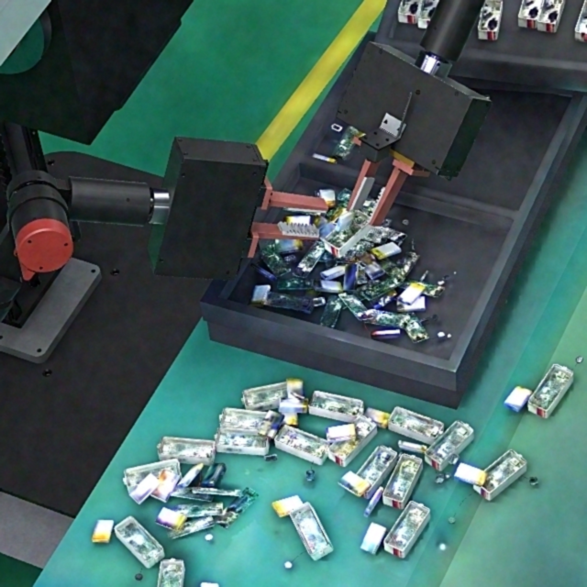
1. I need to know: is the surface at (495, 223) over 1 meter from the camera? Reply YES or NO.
YES
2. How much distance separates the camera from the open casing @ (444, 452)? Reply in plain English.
In this image, the depth of the open casing @ (444, 452) is roughly 2.15 meters.
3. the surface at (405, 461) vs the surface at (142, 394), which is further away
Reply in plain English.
Given the surface at (405, 461) and the surface at (142, 394), the farther one from the lens is the surface at (142, 394).
